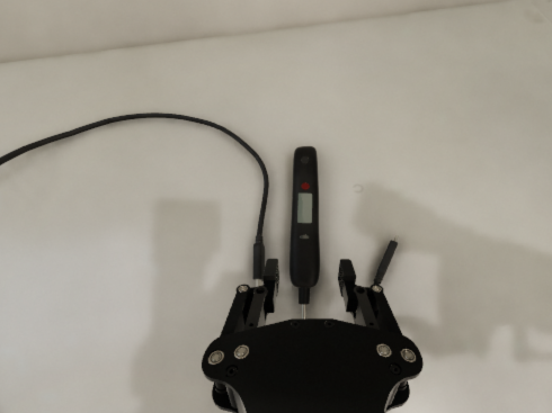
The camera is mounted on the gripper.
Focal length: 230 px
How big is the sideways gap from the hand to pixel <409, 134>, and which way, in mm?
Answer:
Right: 112 millimetres.
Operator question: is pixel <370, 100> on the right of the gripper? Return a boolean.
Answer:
True
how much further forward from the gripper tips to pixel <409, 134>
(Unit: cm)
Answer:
14 centimetres.
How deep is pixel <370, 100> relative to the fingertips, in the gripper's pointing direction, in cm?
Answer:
18 centimetres.
